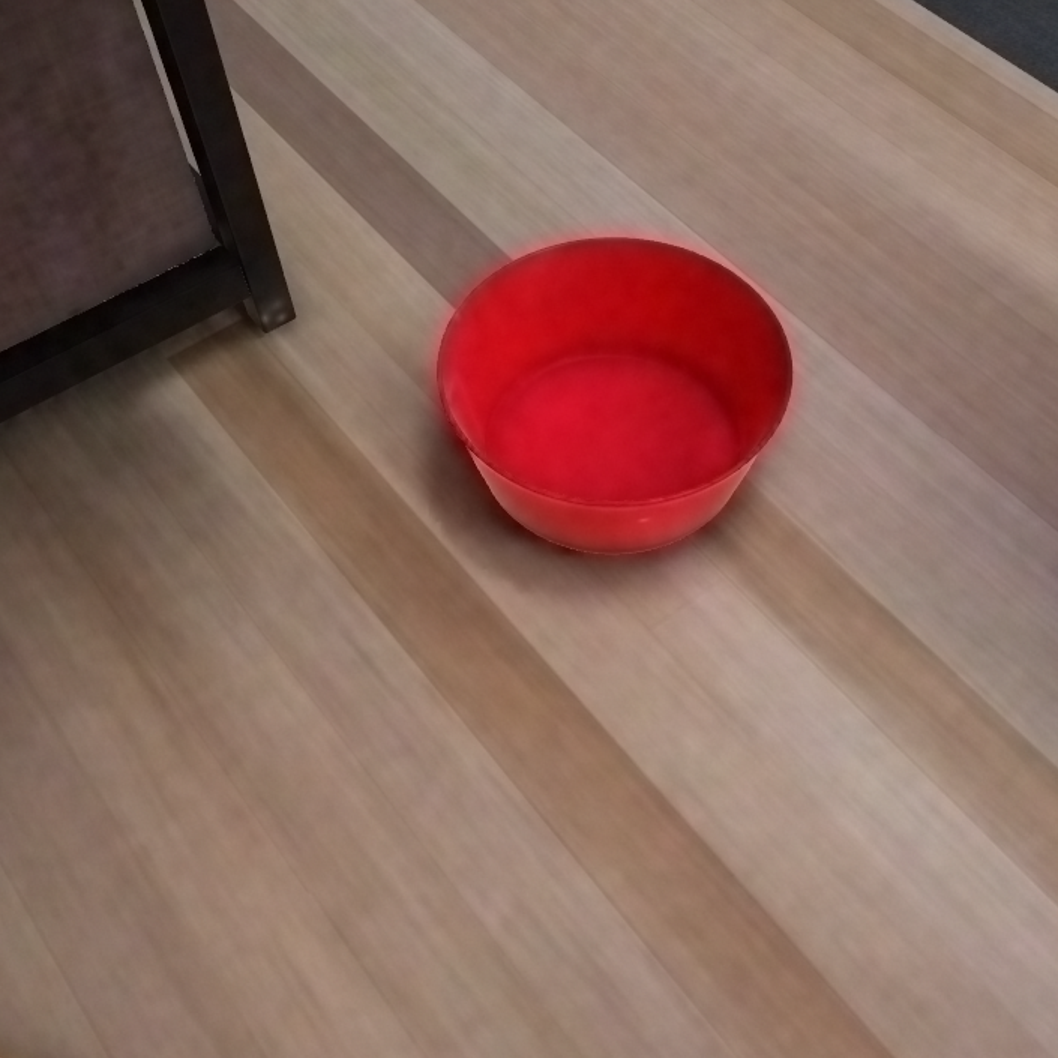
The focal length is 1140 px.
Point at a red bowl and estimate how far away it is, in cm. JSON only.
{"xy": [601, 335], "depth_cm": 43.4}
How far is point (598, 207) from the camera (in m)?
0.483
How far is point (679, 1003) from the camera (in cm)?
32.5
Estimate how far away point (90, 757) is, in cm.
36.4
